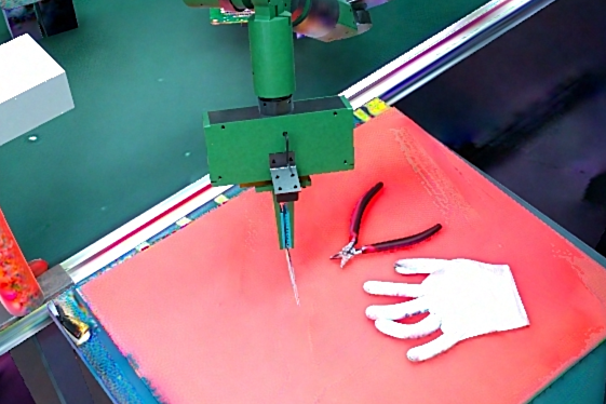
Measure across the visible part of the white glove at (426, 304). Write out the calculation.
True span ≈ 17.8 cm
Endpoints: (374, 322), (512, 276)
Span in the image = √((512 − 374)² + (322 − 276)²) = 145 px
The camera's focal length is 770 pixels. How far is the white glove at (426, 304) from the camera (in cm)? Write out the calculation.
Distance = focal length × true span / span in the image = 770 × 17.8 / 145 = 94.5 cm
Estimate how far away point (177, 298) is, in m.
0.93
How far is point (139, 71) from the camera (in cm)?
121.8
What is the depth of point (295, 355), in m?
0.87
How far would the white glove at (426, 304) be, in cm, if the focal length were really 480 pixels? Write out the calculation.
Distance = focal length × true span / span in the image = 480 × 17.8 / 145 = 58.9 cm
